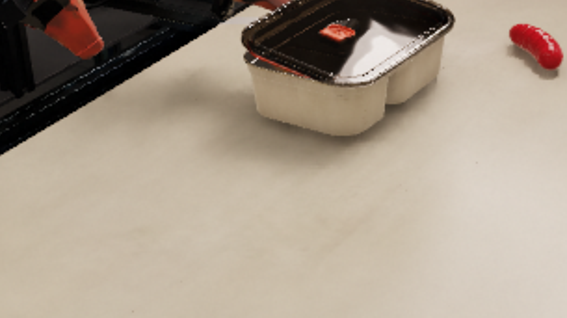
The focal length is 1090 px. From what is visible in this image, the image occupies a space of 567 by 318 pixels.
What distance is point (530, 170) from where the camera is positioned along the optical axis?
3.333ft

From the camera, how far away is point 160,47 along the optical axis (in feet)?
4.616

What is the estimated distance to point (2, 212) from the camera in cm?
98.4

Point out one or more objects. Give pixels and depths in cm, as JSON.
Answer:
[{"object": "steel lunch box", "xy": [287, 101], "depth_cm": 109.4}, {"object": "red sausage", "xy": [541, 41], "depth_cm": 120.5}, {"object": "dark clear lid", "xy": [289, 38], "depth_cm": 110.2}]

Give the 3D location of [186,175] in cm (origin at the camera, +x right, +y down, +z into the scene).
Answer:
(-9.2, 1.6, 103.2)

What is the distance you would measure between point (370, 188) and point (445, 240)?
10.4cm

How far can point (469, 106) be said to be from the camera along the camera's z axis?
44.66 inches

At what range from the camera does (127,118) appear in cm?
114.7

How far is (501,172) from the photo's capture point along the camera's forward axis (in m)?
1.015

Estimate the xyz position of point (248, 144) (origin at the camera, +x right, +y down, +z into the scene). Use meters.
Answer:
(-0.035, -0.015, 1.083)

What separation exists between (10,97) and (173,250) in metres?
0.419

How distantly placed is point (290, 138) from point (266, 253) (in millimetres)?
206

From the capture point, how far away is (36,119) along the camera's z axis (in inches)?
48.69

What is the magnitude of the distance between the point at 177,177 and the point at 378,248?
0.220 metres

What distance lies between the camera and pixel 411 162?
1.037m
